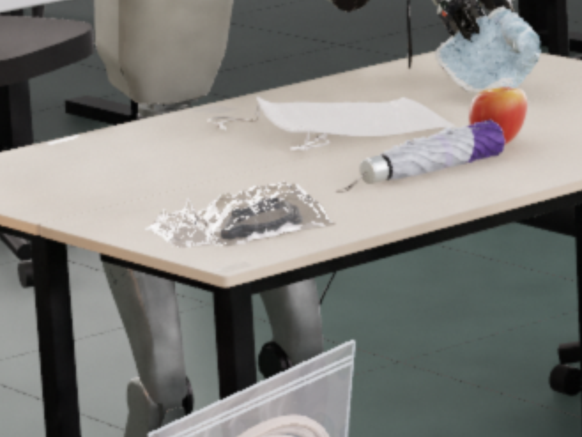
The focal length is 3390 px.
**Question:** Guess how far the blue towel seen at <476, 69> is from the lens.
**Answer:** 5.11 m.

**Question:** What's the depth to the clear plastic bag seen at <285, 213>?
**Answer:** 4.43 m.

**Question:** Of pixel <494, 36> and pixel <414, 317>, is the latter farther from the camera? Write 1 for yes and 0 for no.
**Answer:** 1

